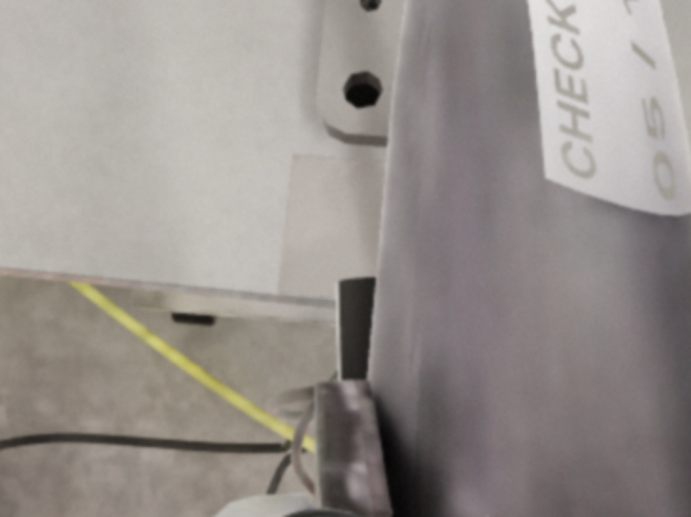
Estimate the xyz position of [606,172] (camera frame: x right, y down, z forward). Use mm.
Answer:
(30, -10, 155)

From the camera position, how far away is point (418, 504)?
14.7 cm

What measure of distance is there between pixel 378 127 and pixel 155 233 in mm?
68

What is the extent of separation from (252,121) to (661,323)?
0.23 m

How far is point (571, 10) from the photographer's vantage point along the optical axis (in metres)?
0.16

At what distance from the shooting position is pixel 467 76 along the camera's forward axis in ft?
0.52

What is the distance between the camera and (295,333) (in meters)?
1.10

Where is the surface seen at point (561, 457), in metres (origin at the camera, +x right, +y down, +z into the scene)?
(0.023, 0.022, 0.145)

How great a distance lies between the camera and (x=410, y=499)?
0.486 feet

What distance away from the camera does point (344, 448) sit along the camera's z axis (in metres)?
0.15

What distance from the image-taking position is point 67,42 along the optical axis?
36.9 centimetres

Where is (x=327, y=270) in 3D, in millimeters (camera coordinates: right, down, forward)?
(-5, 3, 358)

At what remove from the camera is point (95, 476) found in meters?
1.08

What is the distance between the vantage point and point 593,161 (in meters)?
0.15

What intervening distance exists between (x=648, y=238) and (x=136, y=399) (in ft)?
3.18
